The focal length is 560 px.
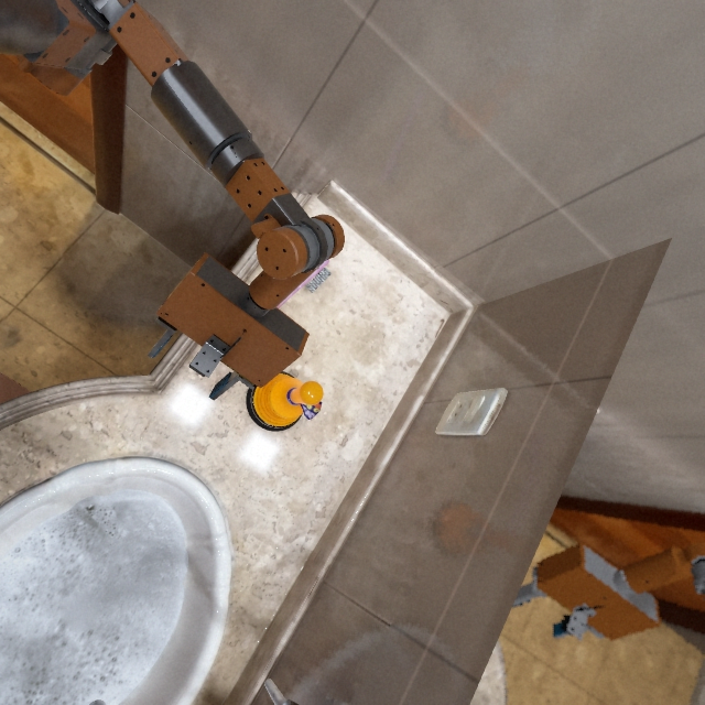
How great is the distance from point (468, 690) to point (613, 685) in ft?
0.47

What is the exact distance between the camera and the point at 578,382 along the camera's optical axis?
25.08 inches

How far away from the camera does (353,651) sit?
0.66 m

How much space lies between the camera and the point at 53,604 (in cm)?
81.6

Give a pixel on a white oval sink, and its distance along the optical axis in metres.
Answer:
(164, 682), 0.820 metres

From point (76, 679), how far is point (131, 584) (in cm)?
14.2

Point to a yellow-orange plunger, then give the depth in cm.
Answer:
(282,403), 82.0 cm

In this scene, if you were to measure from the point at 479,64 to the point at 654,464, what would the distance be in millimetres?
447

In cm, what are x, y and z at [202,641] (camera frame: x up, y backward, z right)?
(-41.7, -80.9, -21.7)

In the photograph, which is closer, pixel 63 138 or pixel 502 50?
pixel 502 50

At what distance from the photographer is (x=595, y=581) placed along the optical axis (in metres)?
0.45

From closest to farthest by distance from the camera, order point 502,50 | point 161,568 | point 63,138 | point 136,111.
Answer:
1. point 502,50
2. point 161,568
3. point 136,111
4. point 63,138

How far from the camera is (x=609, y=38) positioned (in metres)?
0.52

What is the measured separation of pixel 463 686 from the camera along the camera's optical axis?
19.57 inches

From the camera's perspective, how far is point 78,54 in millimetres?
523

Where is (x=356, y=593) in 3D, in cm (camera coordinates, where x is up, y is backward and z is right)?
(-31.7, -73.9, 0.5)

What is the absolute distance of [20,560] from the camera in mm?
807

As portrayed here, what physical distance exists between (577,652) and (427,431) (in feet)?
1.50

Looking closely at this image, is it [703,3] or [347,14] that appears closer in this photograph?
[703,3]
